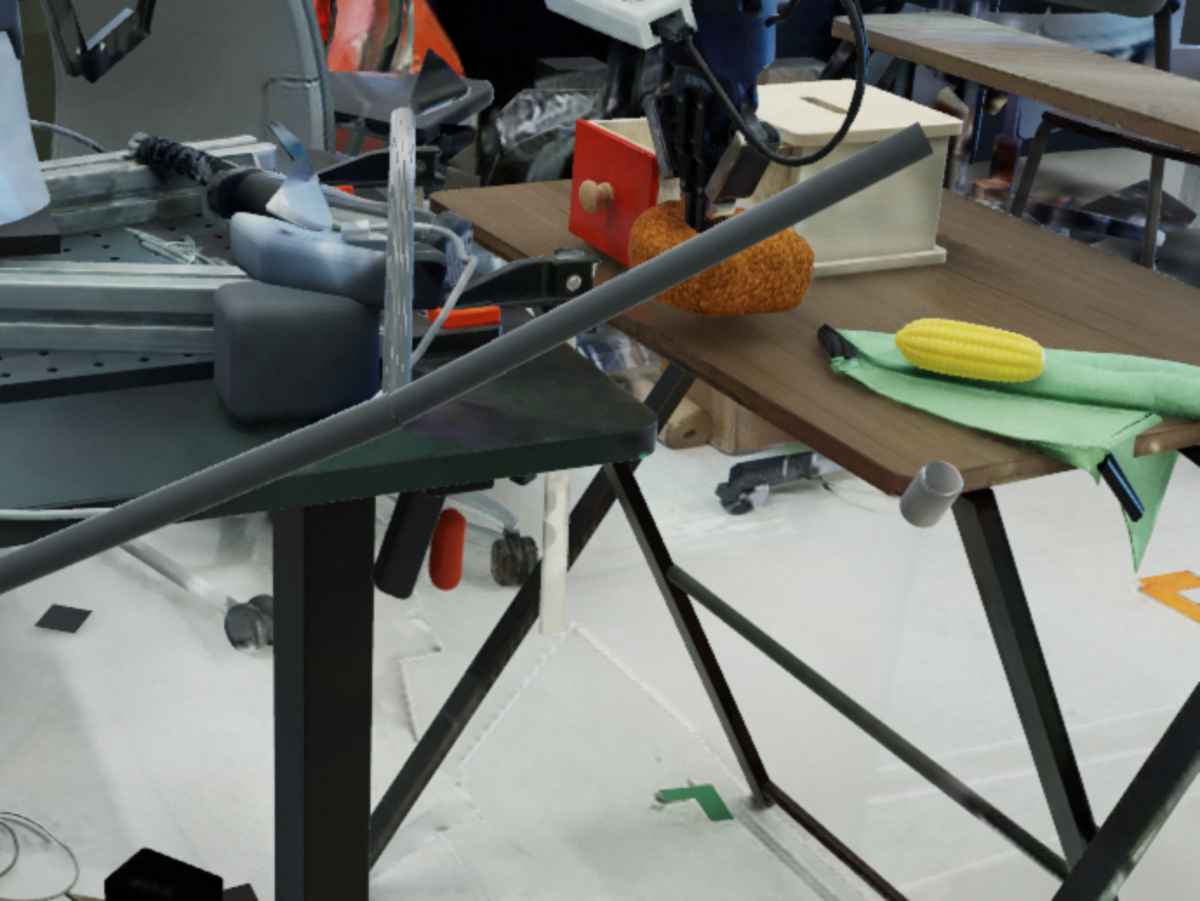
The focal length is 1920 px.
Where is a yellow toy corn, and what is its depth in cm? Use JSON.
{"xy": [1028, 355], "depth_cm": 120.0}
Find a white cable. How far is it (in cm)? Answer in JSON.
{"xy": [65, 515], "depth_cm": 89.7}
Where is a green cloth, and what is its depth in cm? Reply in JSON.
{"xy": [1068, 400], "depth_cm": 120.9}
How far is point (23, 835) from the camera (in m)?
1.905
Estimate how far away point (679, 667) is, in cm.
229.4
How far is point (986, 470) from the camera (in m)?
1.118
